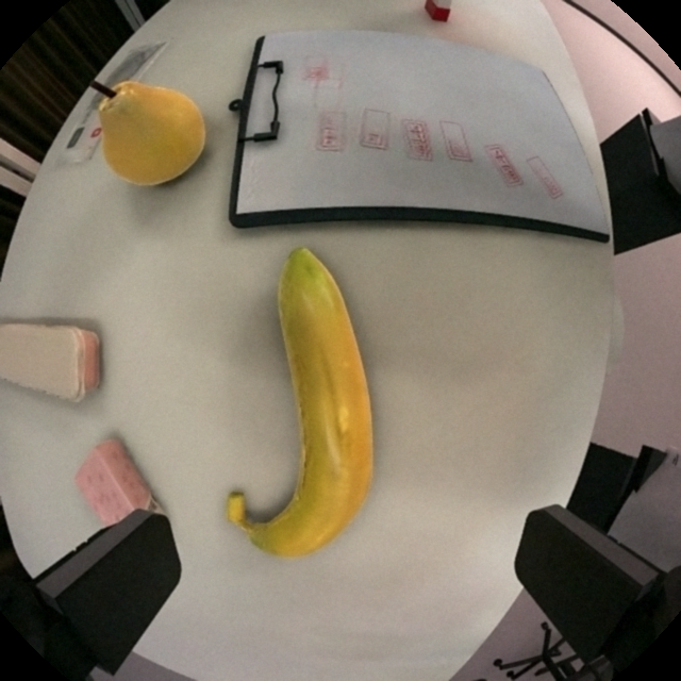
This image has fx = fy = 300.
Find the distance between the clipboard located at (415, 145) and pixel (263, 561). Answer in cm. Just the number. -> 31.3
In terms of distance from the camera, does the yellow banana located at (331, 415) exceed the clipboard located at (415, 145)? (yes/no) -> no
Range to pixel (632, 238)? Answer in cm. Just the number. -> 32.7
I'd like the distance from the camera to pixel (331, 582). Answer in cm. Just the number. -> 17.0
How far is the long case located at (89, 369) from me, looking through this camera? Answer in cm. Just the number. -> 15.7
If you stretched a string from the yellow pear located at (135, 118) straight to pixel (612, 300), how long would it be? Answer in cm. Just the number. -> 36.1
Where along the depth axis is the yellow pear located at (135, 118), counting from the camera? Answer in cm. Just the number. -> 10.4
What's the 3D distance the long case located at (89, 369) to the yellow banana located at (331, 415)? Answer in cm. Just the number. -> 17.3
